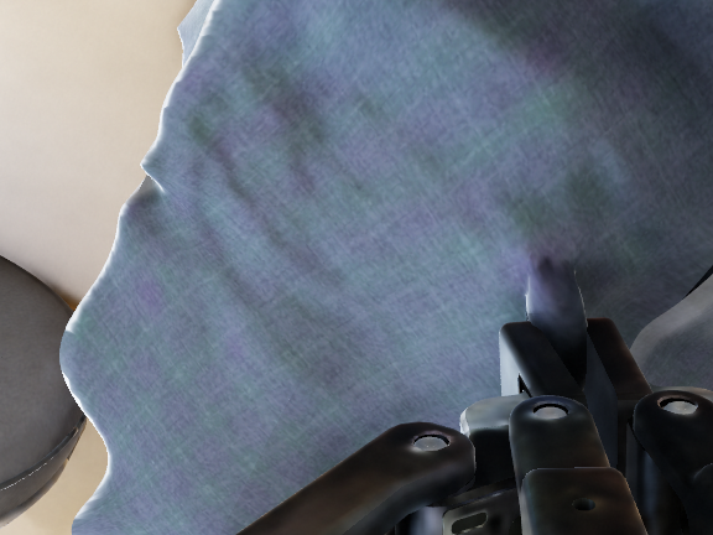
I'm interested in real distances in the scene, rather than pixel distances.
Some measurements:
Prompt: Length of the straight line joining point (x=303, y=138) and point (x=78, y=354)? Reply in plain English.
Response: distance from point (x=303, y=138) to point (x=78, y=354) is roughly 0.08 m

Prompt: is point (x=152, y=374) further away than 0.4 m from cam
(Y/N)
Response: N.

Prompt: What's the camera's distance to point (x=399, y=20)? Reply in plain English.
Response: Along the camera's viewing axis, point (x=399, y=20) is 0.16 m out.

